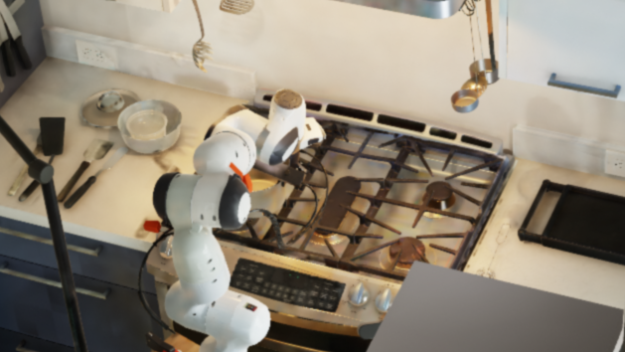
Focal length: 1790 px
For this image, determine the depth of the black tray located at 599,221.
4.53 m

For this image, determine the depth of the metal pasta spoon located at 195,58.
4.55 m

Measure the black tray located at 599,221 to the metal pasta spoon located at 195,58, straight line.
1.10 m

